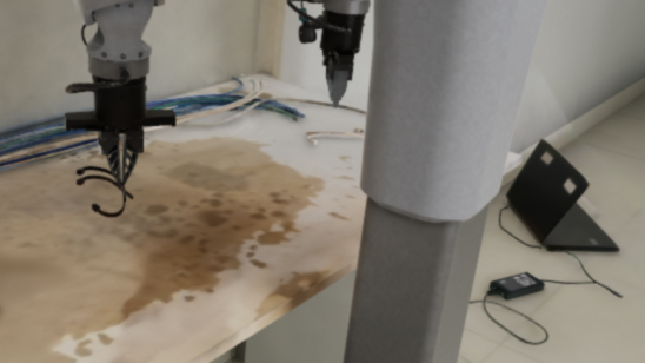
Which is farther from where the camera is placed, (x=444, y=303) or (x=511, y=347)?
(x=511, y=347)

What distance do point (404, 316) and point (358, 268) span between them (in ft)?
0.225

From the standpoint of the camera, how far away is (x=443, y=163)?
2.653 feet

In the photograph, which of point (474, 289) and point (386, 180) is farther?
point (474, 289)

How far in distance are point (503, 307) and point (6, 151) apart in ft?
5.170

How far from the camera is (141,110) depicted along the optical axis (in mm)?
1104

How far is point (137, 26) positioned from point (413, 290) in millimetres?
457

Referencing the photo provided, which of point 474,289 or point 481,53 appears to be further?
point 474,289

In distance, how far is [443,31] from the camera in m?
0.754

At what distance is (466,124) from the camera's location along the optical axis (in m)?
0.791

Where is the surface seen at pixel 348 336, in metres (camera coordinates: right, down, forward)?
(0.029, 0.168, 0.944)

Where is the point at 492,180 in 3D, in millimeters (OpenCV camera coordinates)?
(170, -1, 872)

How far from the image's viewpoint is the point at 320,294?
183.2 centimetres

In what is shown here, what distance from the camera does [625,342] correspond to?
7.765 ft

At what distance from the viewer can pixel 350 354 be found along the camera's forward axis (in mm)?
949

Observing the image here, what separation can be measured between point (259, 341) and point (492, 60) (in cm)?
133.2

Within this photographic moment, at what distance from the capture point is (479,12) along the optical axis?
736 mm
